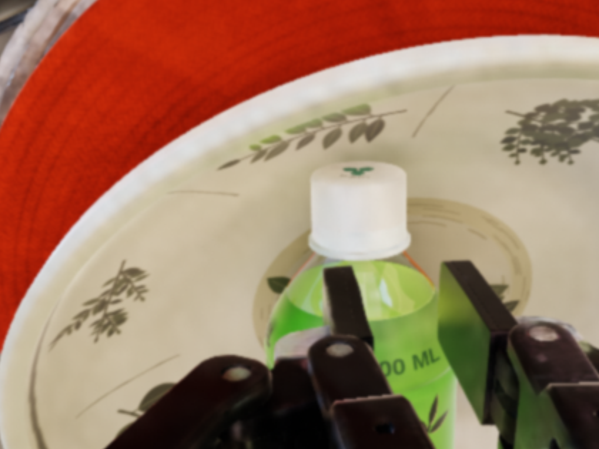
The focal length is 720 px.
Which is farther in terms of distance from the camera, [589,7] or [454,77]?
[589,7]

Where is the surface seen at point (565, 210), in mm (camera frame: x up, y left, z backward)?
(6, -108, -296)

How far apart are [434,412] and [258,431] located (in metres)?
0.121

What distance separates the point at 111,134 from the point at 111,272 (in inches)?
1.91

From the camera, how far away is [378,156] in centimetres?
26.7

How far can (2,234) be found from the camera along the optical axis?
0.277 m

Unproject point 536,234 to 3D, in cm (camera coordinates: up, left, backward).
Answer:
(-0.4, -10.0, -30.4)

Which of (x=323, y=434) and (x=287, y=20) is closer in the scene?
(x=323, y=434)

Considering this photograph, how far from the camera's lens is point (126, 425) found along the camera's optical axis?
1.043 ft

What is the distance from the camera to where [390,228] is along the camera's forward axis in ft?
0.720

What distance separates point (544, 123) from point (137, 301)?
16.4 cm

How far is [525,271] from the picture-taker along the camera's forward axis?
318 mm

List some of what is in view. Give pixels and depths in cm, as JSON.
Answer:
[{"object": "white bottle cap", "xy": [345, 187], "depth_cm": 21.4}]

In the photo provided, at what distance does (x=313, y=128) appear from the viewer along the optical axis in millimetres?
233

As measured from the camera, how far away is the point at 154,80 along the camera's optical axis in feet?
0.802

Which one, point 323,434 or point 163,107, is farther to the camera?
point 163,107

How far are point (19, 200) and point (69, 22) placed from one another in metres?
0.071

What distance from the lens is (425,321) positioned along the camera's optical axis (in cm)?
22.2
